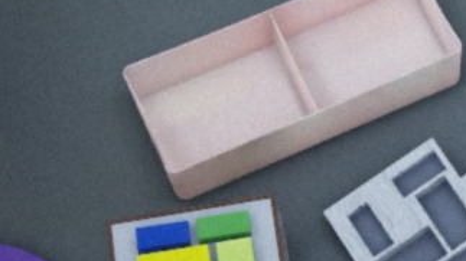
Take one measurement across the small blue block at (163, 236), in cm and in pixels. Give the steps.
Actual size ≈ 4.3 cm
Opposite edges: (137, 240), (190, 232)
Apparent size = √((190 - 137)² + (240 - 232)²) = 54 px
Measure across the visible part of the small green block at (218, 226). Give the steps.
Actual size ≈ 4.2 cm
Opposite edges: (197, 230), (249, 222)
Apparent size = √((249 - 197)² + (230 - 222)²) = 53 px
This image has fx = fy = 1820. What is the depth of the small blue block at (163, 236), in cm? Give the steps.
Depth = focal length × actual size / apparent size = 1820 × 4.3 / 54 = 144.9 cm
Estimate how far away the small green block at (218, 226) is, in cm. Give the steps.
Depth = focal length × actual size / apparent size = 1820 × 4.2 / 53 = 144.2 cm
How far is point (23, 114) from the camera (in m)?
1.655
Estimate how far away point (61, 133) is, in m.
1.647
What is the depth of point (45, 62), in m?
1.677
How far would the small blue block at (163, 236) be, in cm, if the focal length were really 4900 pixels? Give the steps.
Depth = focal length × actual size / apparent size = 4900 × 4.3 / 54 = 390.2 cm
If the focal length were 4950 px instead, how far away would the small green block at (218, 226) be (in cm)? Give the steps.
Depth = focal length × actual size / apparent size = 4950 × 4.2 / 53 = 392.3 cm
